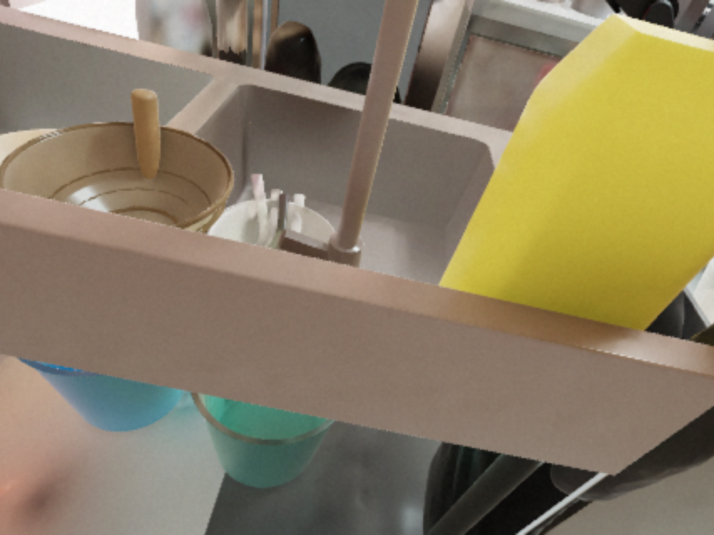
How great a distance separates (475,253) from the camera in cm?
31.0

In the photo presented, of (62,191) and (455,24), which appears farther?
(455,24)

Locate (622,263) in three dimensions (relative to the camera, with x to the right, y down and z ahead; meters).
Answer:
(0.167, -0.003, 0.271)

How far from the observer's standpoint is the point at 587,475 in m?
0.446

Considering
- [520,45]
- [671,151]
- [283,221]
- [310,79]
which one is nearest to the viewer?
[671,151]

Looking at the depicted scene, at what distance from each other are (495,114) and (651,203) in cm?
153.7

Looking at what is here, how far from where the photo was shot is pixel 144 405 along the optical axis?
0.962m

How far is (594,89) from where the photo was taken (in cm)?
22.1

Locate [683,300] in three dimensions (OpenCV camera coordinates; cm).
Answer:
(36.8, 3.7, 48.7)

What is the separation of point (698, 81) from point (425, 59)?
5.197 ft

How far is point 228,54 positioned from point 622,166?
2026 millimetres

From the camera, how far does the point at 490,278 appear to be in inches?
11.76

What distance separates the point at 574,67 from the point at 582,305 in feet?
0.497

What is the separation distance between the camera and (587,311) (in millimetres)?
300

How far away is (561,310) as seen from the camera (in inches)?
11.91

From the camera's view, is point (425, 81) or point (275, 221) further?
point (425, 81)

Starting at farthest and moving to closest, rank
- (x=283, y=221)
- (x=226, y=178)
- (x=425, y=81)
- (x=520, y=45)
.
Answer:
(x=425, y=81), (x=520, y=45), (x=283, y=221), (x=226, y=178)

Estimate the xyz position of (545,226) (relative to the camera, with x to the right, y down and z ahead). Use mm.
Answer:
(114, -25, 262)

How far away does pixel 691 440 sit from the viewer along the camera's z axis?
364 mm

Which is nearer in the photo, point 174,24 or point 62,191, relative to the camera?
point 62,191

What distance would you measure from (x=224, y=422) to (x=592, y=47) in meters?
1.086

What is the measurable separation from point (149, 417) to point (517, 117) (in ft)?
5.055

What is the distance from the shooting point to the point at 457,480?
782mm
